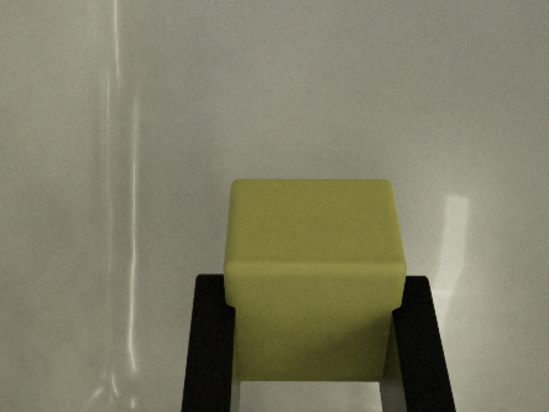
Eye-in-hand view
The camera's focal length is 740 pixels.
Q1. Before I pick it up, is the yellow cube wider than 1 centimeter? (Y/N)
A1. Y.

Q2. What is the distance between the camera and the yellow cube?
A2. 11.1 centimeters.

